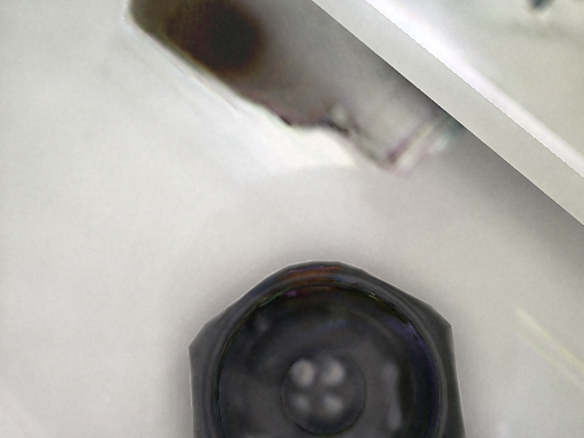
### What distance is the spot at pixel x=130, y=291 from the camera at?
Approximately 14.2 cm.

### Quick one: depth of the spot at pixel x=104, y=140?
Approximately 15.0 cm.

### Which one is closer to the lens, the spot at pixel x=227, y=367 or the spot at pixel x=74, y=7, in this image?
The spot at pixel x=227, y=367.

### what depth is the spot at pixel x=463, y=327 at
Approximately 13.9 cm.

### Tell me how far it is between the spot at pixel x=363, y=179 and the spot at pixel x=130, y=291.
Approximately 5.7 cm.

### Find the real distance, not the image one, between the spot at pixel x=227, y=367 and the spot at pixel x=74, y=7.
Approximately 9.5 cm.

### What is the depth value of the spot at pixel x=363, y=179?
Approximately 14.7 cm.

